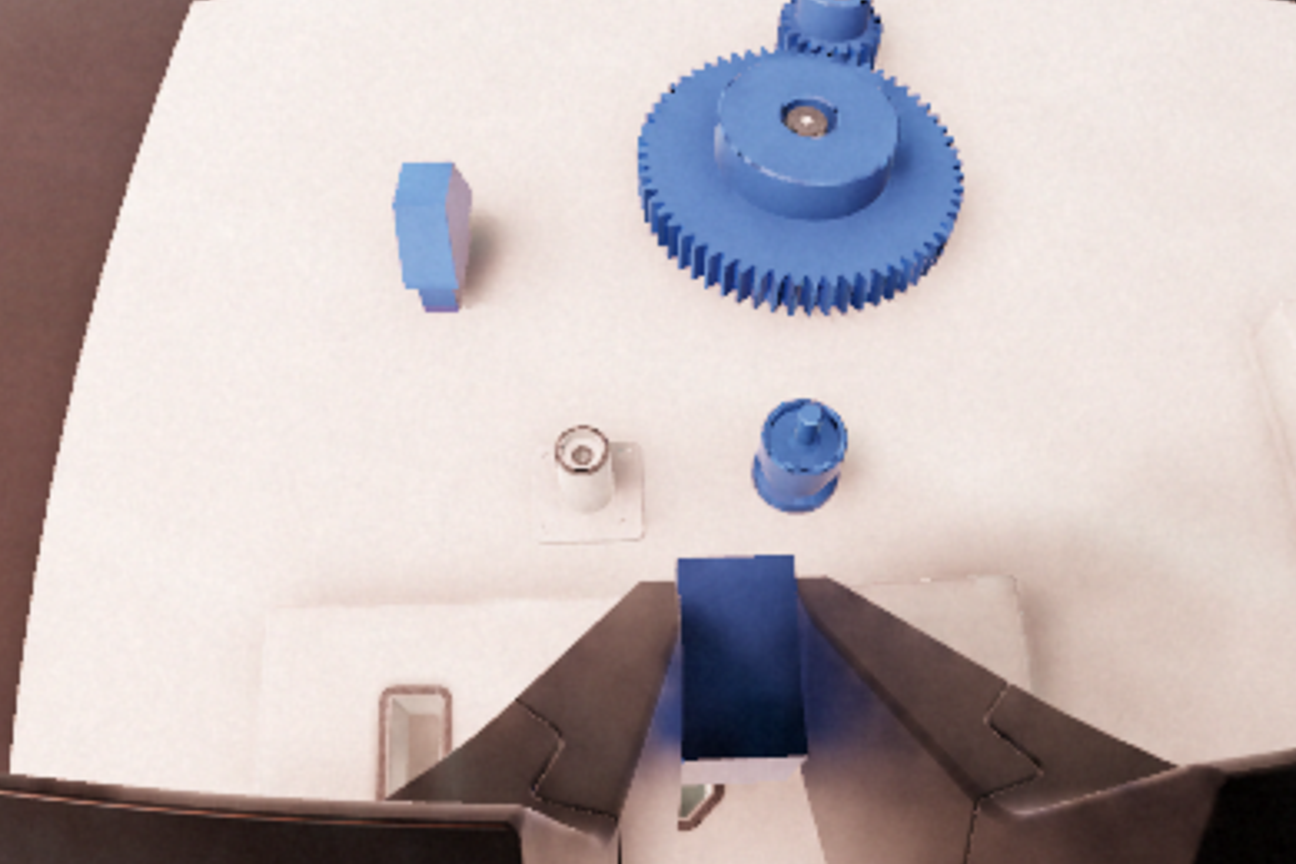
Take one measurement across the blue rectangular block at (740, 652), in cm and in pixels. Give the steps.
Physical span ≈ 2.4 cm
Edges: (737, 555), (745, 784)
Span in pixels = √((745 - 737)² + (784 - 555)²) = 229 px
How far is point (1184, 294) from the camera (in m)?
0.189
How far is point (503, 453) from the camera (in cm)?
17.3
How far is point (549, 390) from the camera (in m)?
0.179
